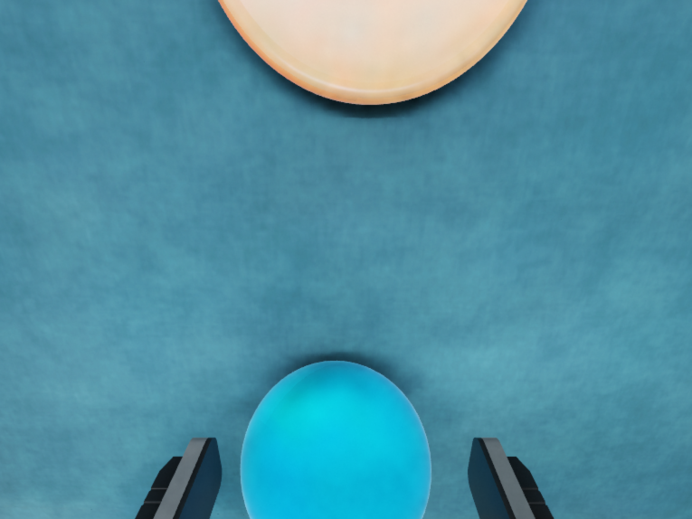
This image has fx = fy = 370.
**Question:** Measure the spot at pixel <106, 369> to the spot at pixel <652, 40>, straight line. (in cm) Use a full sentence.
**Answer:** The segment joining the spot at pixel <106, 369> and the spot at pixel <652, 40> has a length of 21.9cm.

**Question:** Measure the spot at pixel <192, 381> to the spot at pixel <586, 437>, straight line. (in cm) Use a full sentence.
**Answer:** The segment joining the spot at pixel <192, 381> and the spot at pixel <586, 437> has a length of 17.8cm.

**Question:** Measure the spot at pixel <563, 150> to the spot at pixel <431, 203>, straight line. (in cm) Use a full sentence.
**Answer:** The segment joining the spot at pixel <563, 150> and the spot at pixel <431, 203> has a length of 4.5cm.

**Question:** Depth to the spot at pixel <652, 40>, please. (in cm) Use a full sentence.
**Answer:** The distance between the lens and the spot at pixel <652, 40> is 10.8cm.

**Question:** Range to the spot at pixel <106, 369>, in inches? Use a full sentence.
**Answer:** The spot at pixel <106, 369> lies at roughly 5.8in from the camera.

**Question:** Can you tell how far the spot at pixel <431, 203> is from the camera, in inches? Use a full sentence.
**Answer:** Relative to the camera, the spot at pixel <431, 203> sits at a depth of 4.9in.

